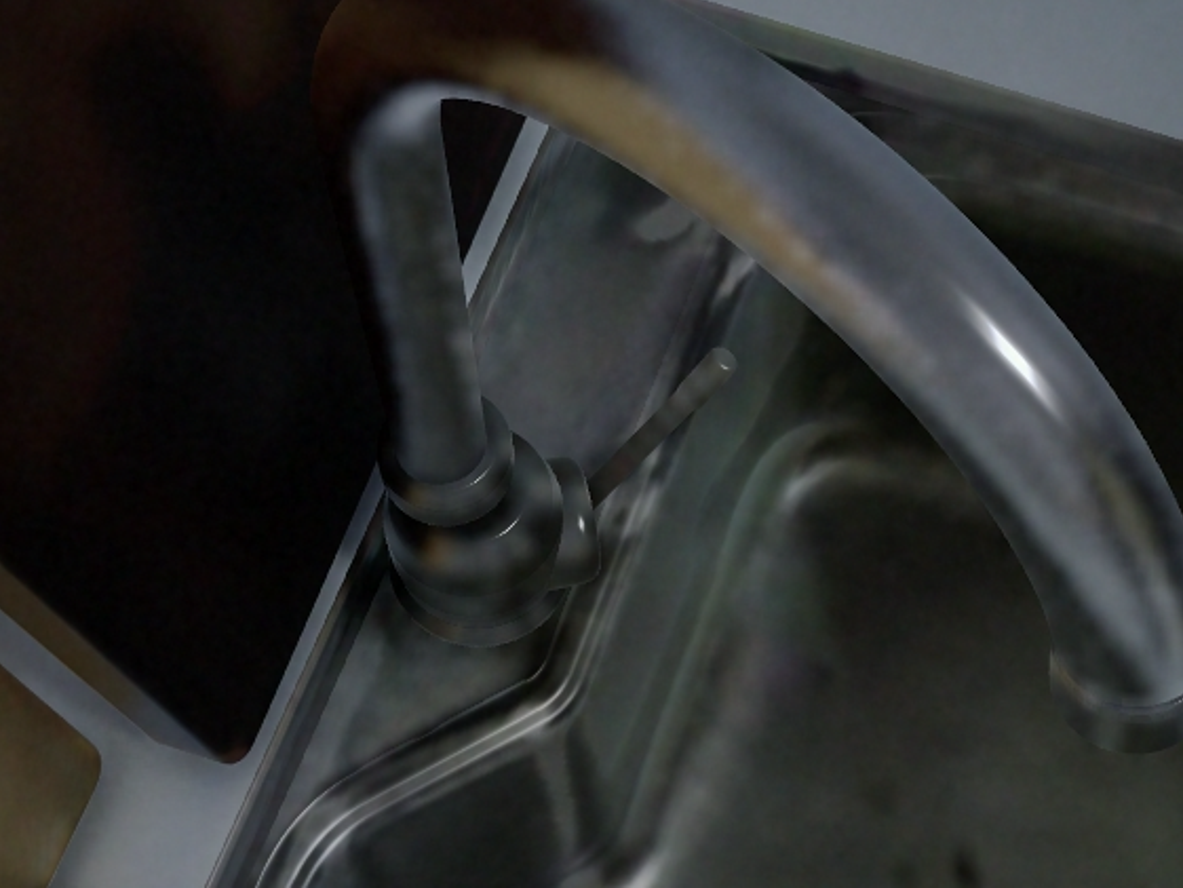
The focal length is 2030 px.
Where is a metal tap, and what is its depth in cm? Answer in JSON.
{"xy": [513, 509], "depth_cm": 51.0}
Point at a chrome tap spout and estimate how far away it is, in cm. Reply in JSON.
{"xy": [1116, 610], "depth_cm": 27.6}
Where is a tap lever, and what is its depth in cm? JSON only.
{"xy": [711, 368], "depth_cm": 50.5}
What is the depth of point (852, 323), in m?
0.262
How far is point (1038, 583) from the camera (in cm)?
28.0
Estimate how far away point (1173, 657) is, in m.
0.285
